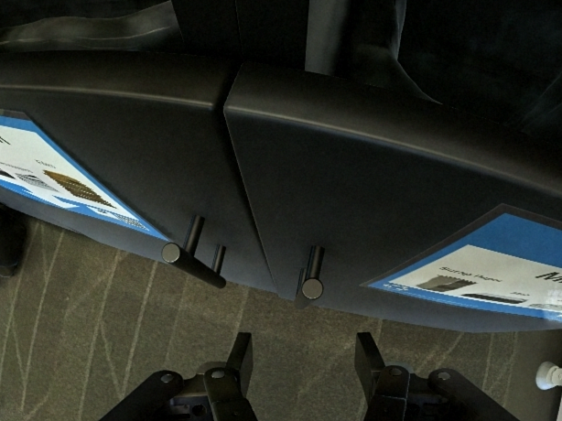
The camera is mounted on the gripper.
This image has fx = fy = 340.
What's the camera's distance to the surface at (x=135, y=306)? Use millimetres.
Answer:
729
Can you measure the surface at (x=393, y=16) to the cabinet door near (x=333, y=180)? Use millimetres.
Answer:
121
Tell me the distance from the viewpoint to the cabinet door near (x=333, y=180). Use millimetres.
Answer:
115
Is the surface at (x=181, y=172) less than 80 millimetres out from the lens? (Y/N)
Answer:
N
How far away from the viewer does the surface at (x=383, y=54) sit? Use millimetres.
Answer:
148
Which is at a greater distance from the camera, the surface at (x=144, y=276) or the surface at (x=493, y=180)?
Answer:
surface at (x=144, y=276)
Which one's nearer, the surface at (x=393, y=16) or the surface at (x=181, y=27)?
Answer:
surface at (x=181, y=27)
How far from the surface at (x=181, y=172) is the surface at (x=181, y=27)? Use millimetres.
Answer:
68
